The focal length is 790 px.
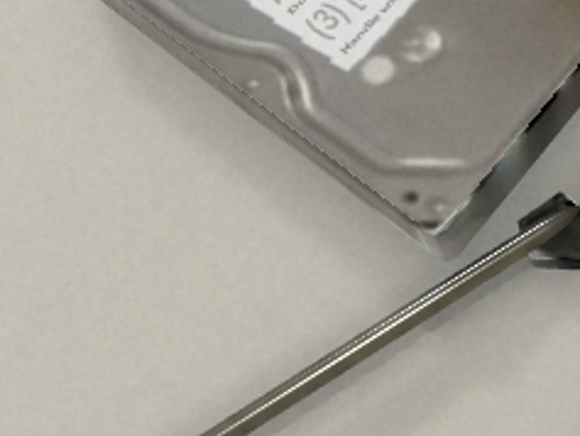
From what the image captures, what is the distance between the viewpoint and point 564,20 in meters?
0.187

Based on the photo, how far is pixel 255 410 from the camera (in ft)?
0.607

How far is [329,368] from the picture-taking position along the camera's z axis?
0.602 feet

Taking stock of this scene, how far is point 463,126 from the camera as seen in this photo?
0.186 metres

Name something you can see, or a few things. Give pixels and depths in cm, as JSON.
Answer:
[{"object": "silver hard drive", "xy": [299, 8], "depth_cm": 21.4}]

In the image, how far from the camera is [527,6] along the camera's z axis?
0.192 m

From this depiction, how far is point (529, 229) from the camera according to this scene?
0.596ft

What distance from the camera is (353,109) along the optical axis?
0.198 metres

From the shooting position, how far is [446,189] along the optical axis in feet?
0.595
